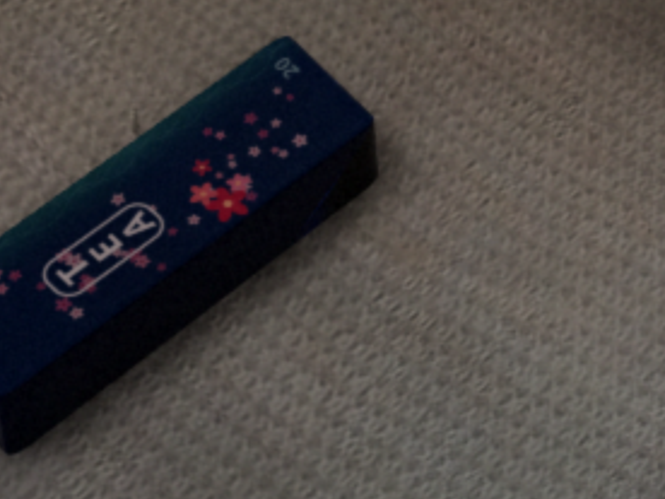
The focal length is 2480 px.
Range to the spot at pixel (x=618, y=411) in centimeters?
80.7
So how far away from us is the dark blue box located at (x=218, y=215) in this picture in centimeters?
82.0
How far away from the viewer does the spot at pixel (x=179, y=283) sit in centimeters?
81.2
